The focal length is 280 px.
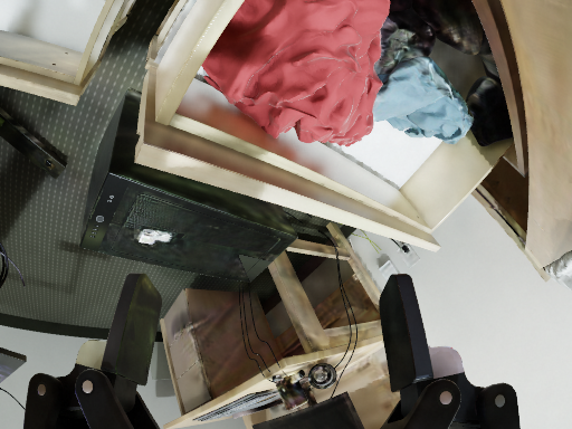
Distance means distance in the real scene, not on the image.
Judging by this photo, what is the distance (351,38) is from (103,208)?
0.532 metres

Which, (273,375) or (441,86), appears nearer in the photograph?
(441,86)

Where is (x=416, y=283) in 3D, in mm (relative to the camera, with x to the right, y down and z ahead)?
(671, 354, 1336)

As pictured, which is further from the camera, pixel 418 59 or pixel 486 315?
pixel 486 315

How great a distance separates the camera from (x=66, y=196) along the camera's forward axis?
2.918ft

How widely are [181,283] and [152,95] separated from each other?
1.511 meters

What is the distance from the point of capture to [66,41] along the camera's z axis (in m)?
0.358

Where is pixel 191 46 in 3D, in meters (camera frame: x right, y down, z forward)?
(-0.071, -0.126, 0.179)

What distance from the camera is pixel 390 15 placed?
29.1 cm

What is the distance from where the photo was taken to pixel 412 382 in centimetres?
6.6

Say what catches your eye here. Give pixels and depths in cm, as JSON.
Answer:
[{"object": "keyboard", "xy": [216, 415], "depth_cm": 101.9}]

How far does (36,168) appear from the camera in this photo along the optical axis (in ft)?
2.466

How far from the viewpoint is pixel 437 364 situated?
69 millimetres

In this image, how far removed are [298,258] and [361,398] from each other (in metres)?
0.960

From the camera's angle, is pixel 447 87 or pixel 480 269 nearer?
pixel 447 87

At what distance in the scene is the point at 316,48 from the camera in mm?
224

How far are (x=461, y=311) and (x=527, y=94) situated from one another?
1318mm

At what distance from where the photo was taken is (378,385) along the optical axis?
1.245 meters
